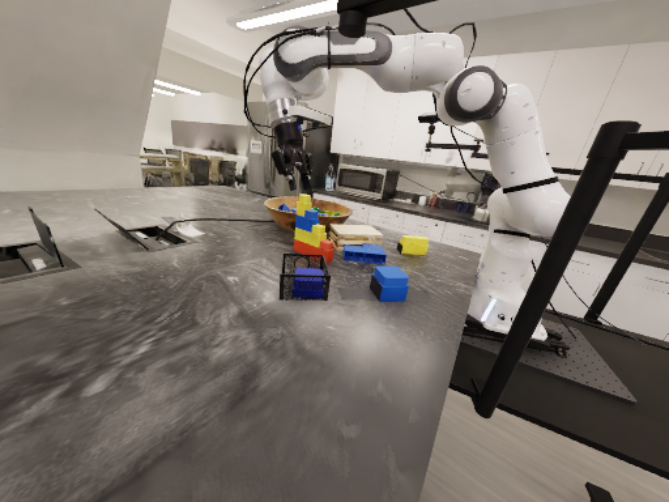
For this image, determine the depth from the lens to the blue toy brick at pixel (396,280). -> About 52.5 cm from the camera.
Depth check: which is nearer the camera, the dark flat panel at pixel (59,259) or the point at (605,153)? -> That's the point at (605,153).
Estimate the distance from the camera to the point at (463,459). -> Depth: 115.9 cm.
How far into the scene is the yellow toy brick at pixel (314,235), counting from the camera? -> The yellow toy brick at pixel (314,235) sits about 69.3 cm away.
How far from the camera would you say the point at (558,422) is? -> Close to 49.7 cm.
